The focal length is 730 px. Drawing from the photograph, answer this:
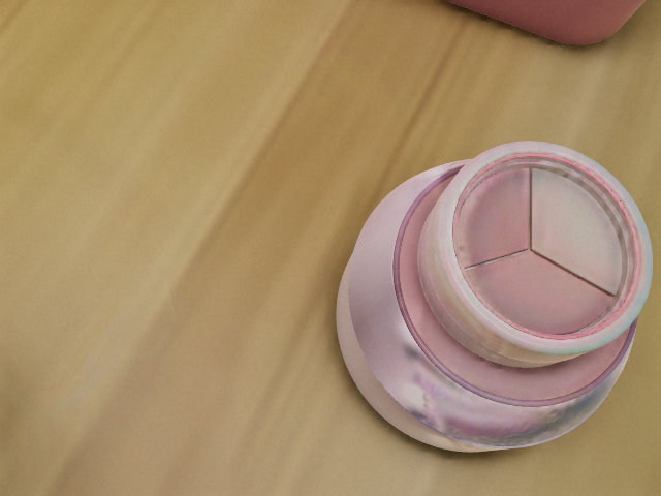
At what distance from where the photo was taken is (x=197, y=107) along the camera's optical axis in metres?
0.23

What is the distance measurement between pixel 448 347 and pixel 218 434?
2.79 inches

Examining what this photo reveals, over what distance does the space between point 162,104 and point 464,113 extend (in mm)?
97

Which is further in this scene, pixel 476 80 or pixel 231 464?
pixel 476 80

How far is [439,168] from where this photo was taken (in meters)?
0.19

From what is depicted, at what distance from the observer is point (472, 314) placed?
0.488 feet

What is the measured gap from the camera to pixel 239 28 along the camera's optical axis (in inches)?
9.41

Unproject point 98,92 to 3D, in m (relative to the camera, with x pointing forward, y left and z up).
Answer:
(0.224, 0.071, 0.047)

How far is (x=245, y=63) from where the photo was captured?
23.5cm

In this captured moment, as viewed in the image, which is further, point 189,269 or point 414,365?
point 189,269

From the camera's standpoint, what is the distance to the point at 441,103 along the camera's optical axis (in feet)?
0.79

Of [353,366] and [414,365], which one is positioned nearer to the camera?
[414,365]

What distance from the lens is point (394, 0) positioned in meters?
0.25

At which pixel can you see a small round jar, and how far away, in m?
(529, 257), 0.155 m

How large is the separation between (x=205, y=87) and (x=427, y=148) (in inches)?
2.87

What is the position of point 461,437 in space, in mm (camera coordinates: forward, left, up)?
(176, -31, -45)

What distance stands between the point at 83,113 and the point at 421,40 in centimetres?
11.3

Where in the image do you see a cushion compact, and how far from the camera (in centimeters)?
(391, 405), 18.4 centimeters

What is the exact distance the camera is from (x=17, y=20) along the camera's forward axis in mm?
228
